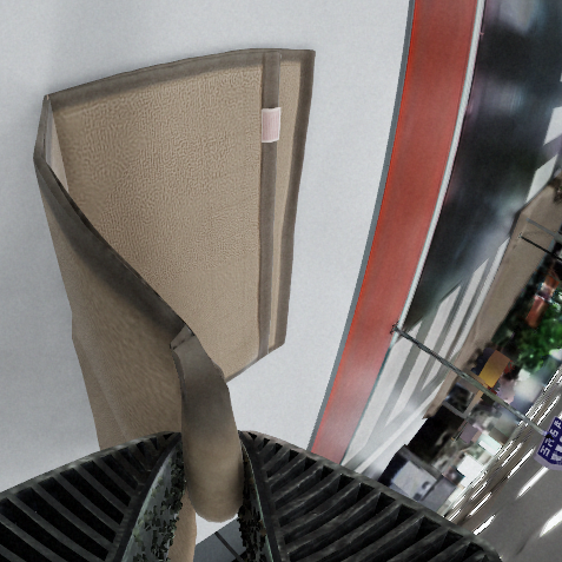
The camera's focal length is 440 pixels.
Prompt: How do the spot at pixel (73,41) and the tan cloth at (192,164) compare, which is closer to the camera?
Response: The spot at pixel (73,41), it seems.

Prompt: Let me know the depth of the spot at pixel (394,52).
Response: The camera is 393 mm from the spot at pixel (394,52).

Prompt: Tell me the distance from the camera to the spot at pixel (114,96).
Response: That's 221 mm.

Prompt: Depth of the spot at pixel (146,90) from the viewer?
Response: 233 mm or so.

Prompt: Does the spot at pixel (317,253) appear deeper in the image than the spot at pixel (388,10)? (yes/no)
Response: yes

Prompt: What's the camera depth reading for the spot at pixel (65,217)?
Response: Approximately 96 mm.

Prompt: From the tan cloth at (192,164), how far is the spot at pixel (146,90)?
Response: Around 66 mm, point to point.

